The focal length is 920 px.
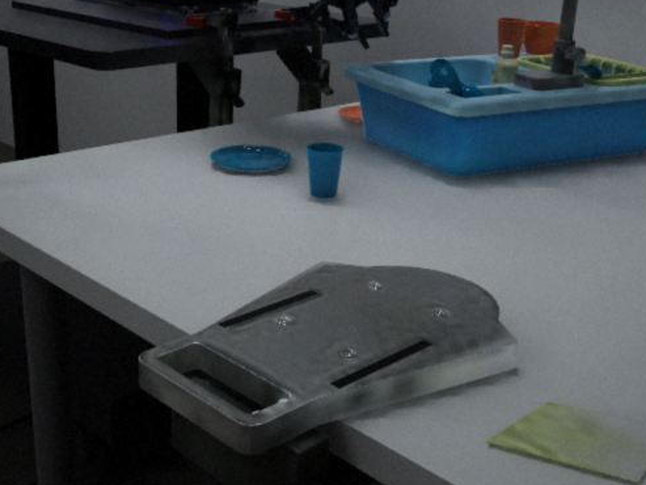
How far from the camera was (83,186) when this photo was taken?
1013 millimetres

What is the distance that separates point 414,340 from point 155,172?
0.53 meters

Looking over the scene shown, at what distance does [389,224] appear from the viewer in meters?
0.93

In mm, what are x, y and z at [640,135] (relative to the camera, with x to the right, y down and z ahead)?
(426, -144, 1229)

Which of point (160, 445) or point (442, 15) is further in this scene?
point (442, 15)

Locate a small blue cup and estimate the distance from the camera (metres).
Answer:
[323, 168], 0.989 metres

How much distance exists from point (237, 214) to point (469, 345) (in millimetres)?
374

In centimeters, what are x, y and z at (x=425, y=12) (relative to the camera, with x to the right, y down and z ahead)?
(22.1, -49.7, 197.8)

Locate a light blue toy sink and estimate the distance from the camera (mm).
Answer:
[389,79], 1158 mm

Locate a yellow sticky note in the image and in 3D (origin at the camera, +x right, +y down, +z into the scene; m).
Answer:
(625,458), at (0.181, 0.129, 0.548)

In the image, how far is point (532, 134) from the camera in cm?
112.7

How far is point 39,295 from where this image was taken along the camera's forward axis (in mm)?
1027

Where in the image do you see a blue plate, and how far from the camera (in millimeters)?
(248, 160), 1123 millimeters

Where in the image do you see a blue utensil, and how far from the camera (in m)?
[451, 83], 1.068 m

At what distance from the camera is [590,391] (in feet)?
2.06

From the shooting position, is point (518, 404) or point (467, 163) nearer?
point (518, 404)

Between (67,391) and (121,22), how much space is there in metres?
0.59

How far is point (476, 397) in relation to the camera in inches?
24.16

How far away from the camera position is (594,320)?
736 mm

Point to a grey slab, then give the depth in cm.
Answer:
(275,379), 58.5 cm

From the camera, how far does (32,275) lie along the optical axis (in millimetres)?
1019

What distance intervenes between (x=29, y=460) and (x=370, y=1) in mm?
1017
